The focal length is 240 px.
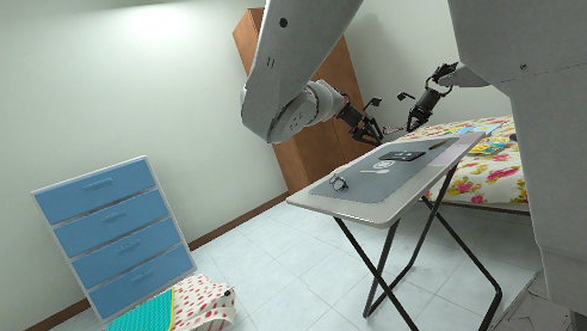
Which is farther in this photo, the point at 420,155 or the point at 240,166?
the point at 240,166

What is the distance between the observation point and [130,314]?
124.6 cm

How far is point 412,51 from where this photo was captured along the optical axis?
7.945 ft

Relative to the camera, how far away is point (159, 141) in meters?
2.096

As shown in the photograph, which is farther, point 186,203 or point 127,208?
point 186,203

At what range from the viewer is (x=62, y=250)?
1.490 meters

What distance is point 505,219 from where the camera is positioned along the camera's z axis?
4.048 ft

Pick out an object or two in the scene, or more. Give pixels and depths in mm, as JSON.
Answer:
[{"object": "black mobile phone", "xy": [391, 157], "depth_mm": 843}, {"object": "colourful candy bag", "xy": [490, 145], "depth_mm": 1076}, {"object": "grey place mat", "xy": [379, 177], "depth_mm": 722}]

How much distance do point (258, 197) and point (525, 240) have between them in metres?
2.040

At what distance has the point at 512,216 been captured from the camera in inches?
48.50

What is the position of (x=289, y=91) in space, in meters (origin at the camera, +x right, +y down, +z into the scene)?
(-0.006, -0.105, 0.336)

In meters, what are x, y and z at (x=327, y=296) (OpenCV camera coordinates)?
(0.161, 0.612, 1.169)

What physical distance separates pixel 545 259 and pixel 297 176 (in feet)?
6.624

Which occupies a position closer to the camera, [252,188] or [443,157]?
[443,157]

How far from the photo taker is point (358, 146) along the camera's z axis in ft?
8.506

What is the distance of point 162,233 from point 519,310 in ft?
6.070

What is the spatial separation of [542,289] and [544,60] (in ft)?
1.985

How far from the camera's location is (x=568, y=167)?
1.105 ft
